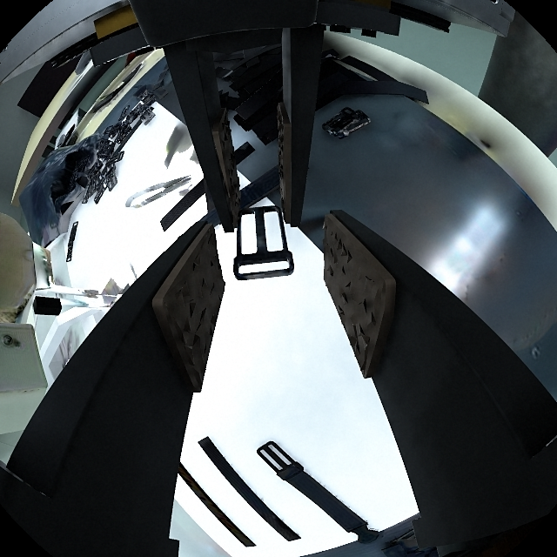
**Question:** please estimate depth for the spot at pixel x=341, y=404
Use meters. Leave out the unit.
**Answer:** 0.16

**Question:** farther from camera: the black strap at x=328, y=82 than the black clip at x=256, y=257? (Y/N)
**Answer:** Y

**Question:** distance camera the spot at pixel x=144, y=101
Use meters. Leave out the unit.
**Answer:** 0.31

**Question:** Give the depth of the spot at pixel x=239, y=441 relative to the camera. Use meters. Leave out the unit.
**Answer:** 0.18

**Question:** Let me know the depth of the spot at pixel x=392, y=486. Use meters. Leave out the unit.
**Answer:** 0.13

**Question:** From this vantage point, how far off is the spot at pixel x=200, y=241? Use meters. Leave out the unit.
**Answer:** 0.06

